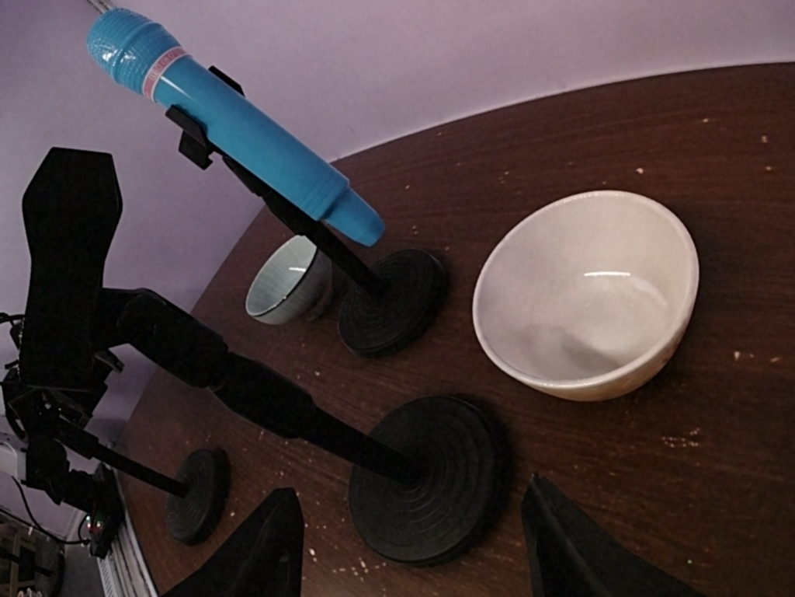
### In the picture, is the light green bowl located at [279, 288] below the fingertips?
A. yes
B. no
B. no

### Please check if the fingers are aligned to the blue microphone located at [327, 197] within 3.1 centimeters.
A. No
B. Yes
A. No

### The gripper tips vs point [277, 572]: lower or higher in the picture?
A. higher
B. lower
A. higher

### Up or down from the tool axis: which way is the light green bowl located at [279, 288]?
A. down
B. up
A. down

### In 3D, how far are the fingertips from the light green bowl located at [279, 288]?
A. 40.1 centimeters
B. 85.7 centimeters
A. 40.1 centimeters

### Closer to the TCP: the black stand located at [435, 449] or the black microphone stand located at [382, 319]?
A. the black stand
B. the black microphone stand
A. the black stand

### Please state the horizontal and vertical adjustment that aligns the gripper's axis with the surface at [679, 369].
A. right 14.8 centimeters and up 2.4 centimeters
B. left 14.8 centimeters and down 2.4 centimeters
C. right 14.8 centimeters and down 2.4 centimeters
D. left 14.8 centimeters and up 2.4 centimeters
C. right 14.8 centimeters and down 2.4 centimeters

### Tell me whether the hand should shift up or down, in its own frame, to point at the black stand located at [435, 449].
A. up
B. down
B. down

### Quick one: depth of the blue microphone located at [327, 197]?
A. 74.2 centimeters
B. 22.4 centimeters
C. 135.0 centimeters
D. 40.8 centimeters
B. 22.4 centimeters

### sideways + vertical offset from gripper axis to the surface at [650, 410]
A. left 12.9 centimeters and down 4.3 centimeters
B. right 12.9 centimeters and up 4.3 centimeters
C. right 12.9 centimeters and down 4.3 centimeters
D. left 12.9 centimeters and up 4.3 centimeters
C. right 12.9 centimeters and down 4.3 centimeters

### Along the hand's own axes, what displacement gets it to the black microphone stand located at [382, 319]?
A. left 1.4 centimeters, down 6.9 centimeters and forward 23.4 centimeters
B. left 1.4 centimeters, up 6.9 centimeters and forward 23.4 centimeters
A. left 1.4 centimeters, down 6.9 centimeters and forward 23.4 centimeters

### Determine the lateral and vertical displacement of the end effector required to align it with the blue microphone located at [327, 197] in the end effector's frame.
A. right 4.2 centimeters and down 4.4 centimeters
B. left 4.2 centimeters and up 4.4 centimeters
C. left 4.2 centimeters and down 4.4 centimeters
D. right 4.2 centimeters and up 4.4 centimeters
B. left 4.2 centimeters and up 4.4 centimeters

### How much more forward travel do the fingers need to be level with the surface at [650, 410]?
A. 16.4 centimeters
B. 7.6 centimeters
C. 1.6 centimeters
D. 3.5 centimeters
B. 7.6 centimeters

